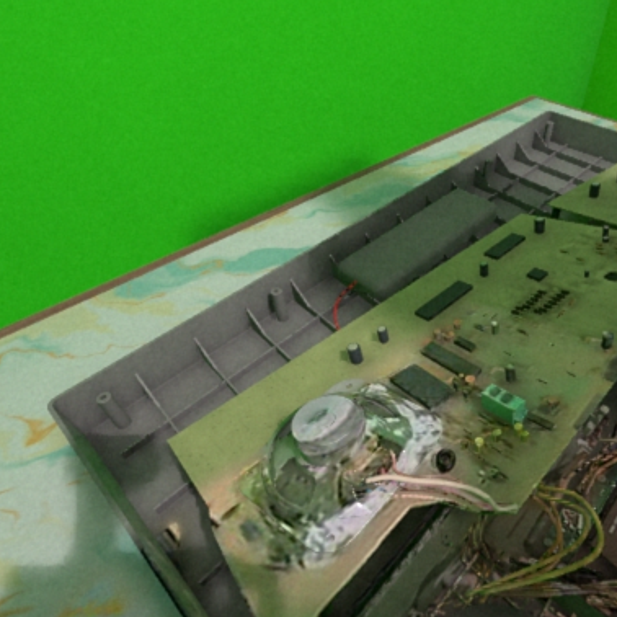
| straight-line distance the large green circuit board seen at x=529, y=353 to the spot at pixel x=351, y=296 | 0.19 m. |
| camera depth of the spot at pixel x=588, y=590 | 0.20 m. |
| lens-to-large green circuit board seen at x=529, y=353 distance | 0.28 m. |
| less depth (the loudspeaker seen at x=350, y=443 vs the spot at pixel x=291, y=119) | The loudspeaker seen at x=350, y=443. |
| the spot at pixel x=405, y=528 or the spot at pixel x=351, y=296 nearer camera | The spot at pixel x=405, y=528. |
